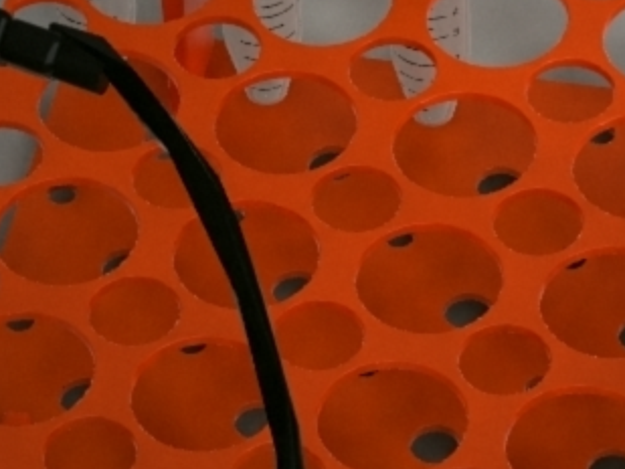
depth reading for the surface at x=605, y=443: 1.004 m
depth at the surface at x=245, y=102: 1.072 m
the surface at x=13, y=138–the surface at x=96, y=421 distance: 0.143 m
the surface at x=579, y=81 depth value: 1.083 m
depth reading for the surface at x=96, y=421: 0.949 m
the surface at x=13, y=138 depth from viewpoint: 1.079 m
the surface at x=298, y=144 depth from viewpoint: 1.063 m
